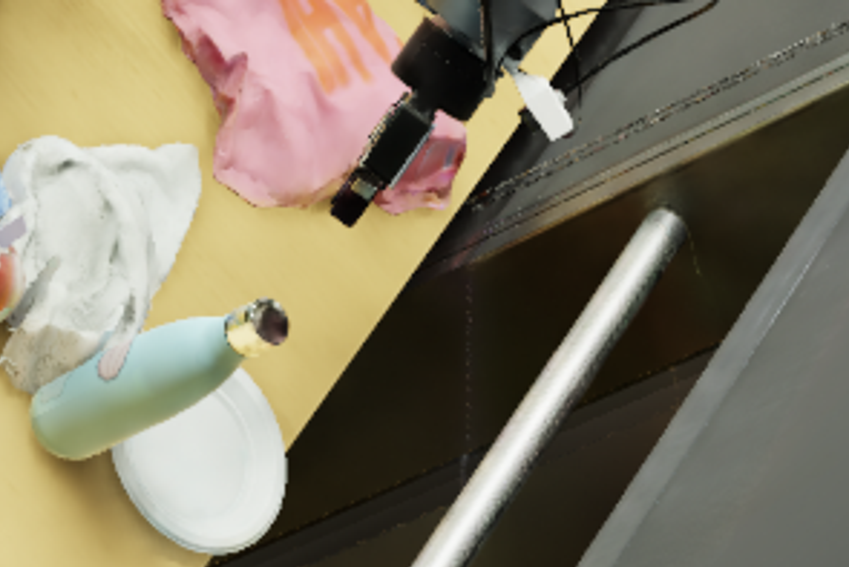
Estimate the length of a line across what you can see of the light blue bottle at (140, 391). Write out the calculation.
True span ≈ 6.7 cm
Edges: (117, 345), (157, 425)
Apparent span = sqrt((157 - 117)^2 + (425 - 345)^2) = 89 px
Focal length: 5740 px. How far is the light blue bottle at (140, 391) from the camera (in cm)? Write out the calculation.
Depth = focal length * true span / apparent span = 5740 * 6.7 / 89 = 432.1 cm
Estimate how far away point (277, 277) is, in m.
4.61
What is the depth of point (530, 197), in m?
4.83
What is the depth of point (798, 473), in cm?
384.0
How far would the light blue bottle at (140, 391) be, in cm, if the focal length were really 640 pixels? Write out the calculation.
Depth = focal length * true span / apparent span = 640 * 6.7 / 89 = 48.2 cm
